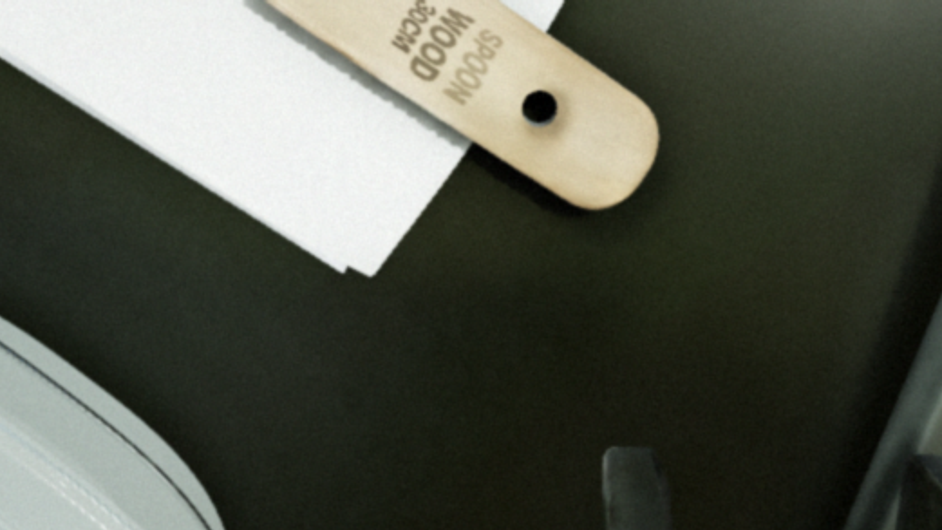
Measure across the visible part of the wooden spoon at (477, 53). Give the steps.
Physical size ≈ 2.2 cm
Edge pixels: (436, 117), (508, 7)
Apparent size = √((508 - 436)² + (117 - 7)²) = 131 px
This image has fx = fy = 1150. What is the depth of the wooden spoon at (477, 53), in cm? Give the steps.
Distance = focal length · physical size / apparent size = 1150 · 2.2 / 131 = 19.3 cm
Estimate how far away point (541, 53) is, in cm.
19.2
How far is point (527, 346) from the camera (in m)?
0.217
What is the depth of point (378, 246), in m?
0.211
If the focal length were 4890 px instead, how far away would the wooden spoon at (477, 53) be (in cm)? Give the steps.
Distance = focal length · physical size / apparent size = 4890 · 2.2 / 131 = 82.1 cm
